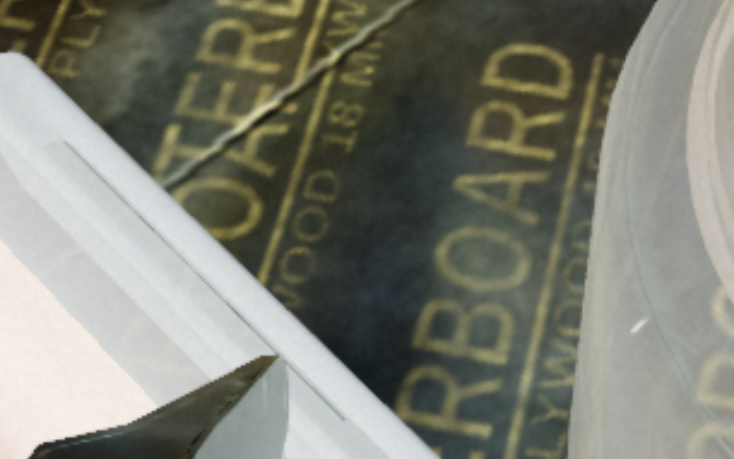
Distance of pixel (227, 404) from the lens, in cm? About 11.2 centimeters
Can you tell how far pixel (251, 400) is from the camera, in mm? About 117 millimeters
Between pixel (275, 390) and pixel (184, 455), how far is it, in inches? About 1.2 inches
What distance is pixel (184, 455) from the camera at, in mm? About 98 millimeters
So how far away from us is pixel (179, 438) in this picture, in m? About 0.101 meters
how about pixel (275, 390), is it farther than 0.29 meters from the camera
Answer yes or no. No
